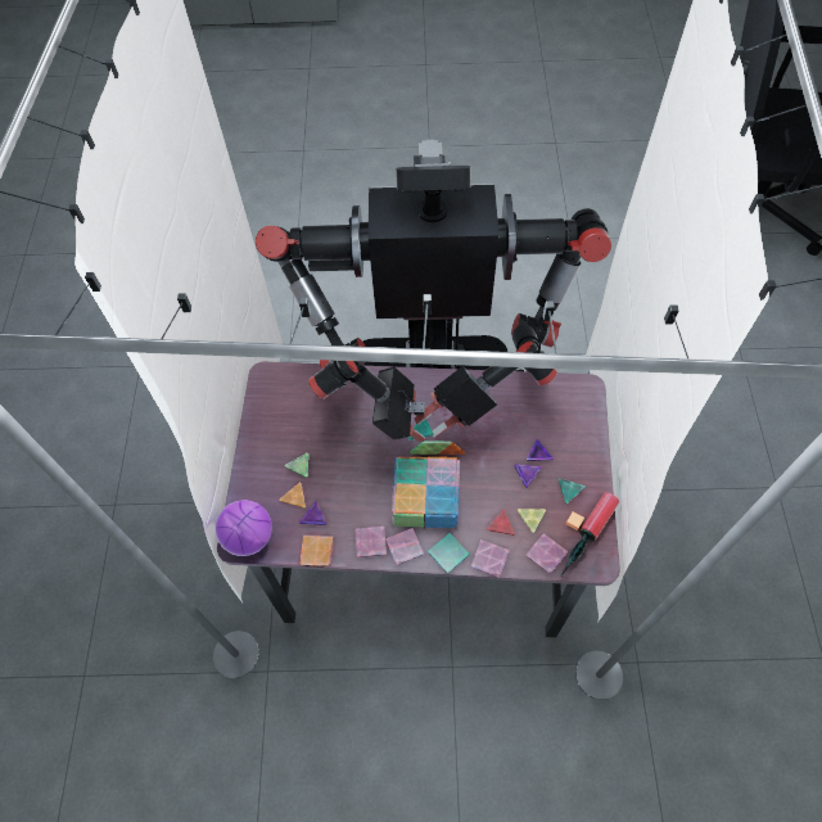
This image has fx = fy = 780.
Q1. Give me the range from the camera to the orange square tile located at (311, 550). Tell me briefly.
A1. Maybe 1.95 m.

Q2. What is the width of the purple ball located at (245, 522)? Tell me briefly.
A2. The purple ball located at (245, 522): about 0.13 m.

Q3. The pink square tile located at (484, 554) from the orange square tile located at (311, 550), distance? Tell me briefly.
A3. It's about 0.43 m.

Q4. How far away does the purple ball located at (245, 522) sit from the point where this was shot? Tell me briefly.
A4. I'd estimate 1.85 m.

